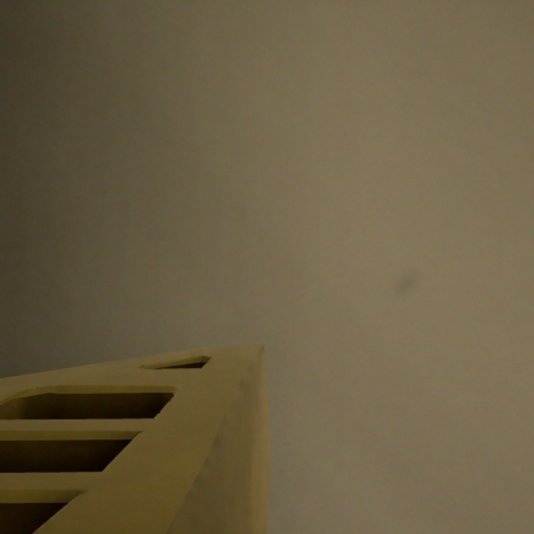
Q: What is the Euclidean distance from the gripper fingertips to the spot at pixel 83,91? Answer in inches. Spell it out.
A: three inches
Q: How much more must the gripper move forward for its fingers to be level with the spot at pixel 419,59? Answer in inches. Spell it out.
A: three inches
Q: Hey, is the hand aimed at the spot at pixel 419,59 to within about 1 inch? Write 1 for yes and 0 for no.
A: 1
